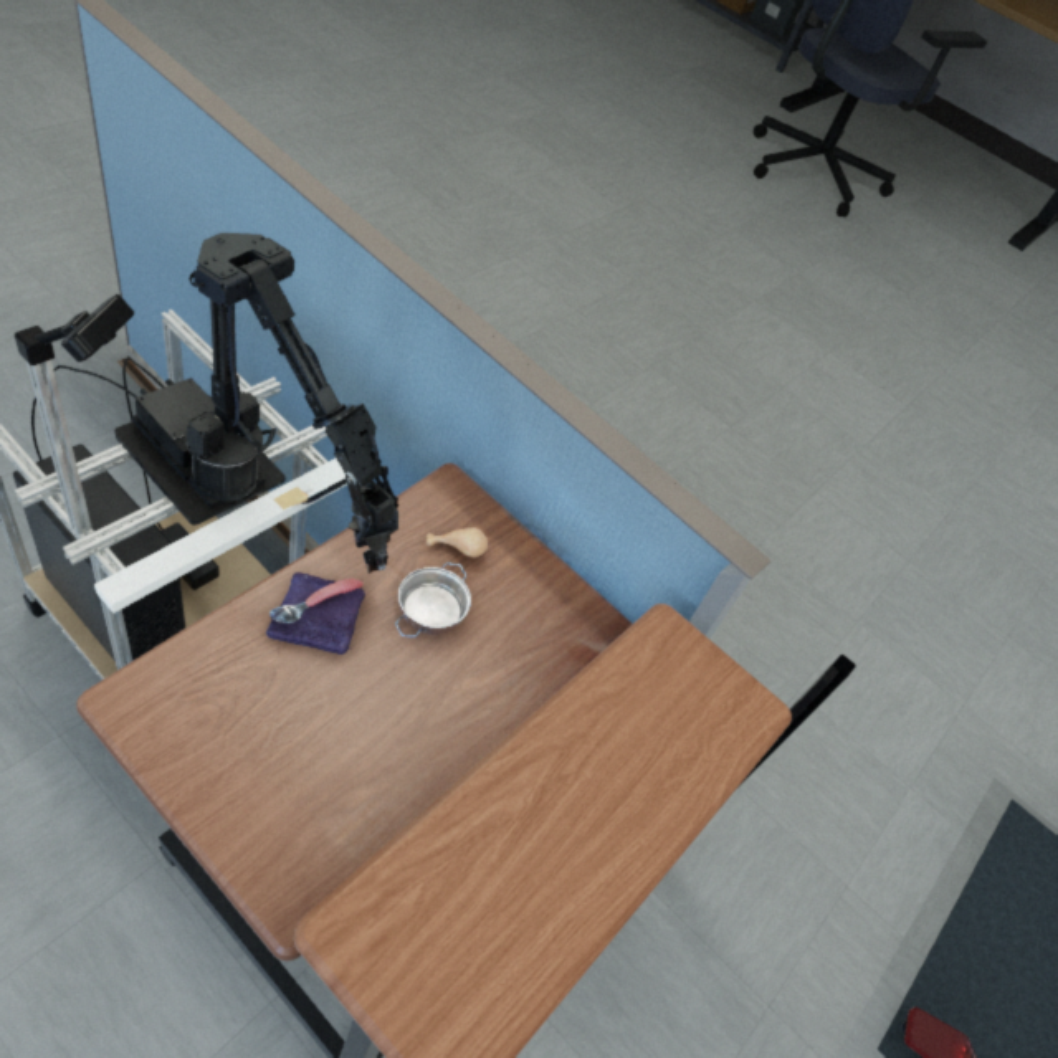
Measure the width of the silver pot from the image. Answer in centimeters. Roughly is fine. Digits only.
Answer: 10
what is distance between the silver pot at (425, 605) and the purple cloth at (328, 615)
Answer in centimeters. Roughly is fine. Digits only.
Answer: 13
